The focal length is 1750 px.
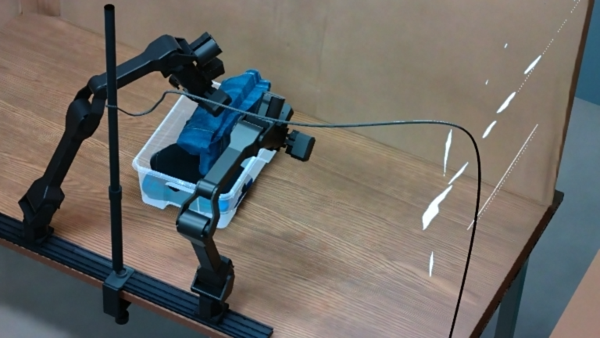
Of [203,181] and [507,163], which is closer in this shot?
[203,181]

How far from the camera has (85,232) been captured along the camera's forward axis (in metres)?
4.38

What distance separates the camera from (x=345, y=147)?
4654 millimetres

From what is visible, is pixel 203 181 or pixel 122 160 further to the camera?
pixel 122 160

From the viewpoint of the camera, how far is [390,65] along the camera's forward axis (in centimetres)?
449.3

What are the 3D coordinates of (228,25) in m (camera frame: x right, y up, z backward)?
(-0.191, 0.383, -4.676)

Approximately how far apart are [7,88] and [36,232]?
620mm

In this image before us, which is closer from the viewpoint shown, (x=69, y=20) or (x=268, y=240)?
(x=268, y=240)

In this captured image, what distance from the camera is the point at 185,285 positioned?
13.995 feet

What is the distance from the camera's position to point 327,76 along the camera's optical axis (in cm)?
462.1

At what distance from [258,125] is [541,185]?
2.905 ft

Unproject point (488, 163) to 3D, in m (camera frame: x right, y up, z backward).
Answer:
(0.490, 0.015, -4.545)

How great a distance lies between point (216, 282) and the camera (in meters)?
4.08

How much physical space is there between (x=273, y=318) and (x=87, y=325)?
1.12 metres

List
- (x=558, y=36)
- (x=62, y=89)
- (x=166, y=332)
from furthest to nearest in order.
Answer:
(x=166, y=332) → (x=62, y=89) → (x=558, y=36)

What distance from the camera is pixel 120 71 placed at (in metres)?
4.10

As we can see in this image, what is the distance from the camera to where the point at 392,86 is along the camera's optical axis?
4536 mm

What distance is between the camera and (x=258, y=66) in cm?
472.0

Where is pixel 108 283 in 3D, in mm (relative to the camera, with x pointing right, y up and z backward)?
(-460, -276, -4221)

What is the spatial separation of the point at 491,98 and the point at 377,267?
51.5 centimetres

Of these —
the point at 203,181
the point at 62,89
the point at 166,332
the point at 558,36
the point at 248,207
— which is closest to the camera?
the point at 203,181

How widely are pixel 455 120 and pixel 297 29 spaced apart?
475 millimetres

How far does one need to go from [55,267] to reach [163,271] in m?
0.27
